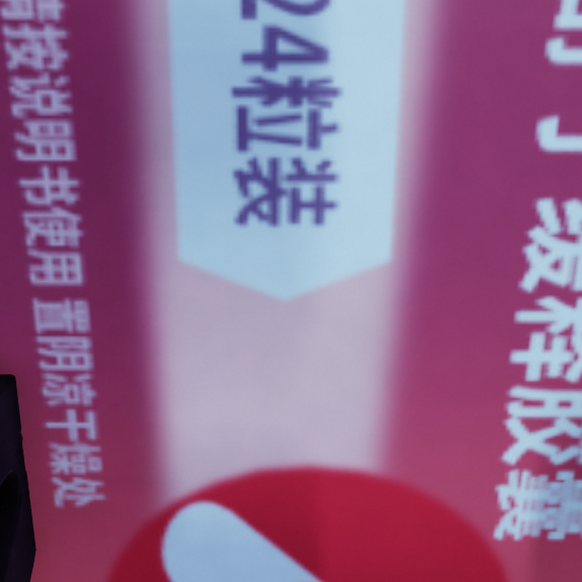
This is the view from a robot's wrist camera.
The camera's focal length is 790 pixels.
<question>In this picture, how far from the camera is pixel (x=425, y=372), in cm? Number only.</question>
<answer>9</answer>
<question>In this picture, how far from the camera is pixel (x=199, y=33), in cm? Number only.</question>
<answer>7</answer>
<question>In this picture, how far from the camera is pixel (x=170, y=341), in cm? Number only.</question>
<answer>8</answer>
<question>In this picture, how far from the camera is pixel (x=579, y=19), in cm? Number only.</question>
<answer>7</answer>
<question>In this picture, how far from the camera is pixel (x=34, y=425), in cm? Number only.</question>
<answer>9</answer>
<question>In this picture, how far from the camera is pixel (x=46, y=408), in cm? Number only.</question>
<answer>9</answer>
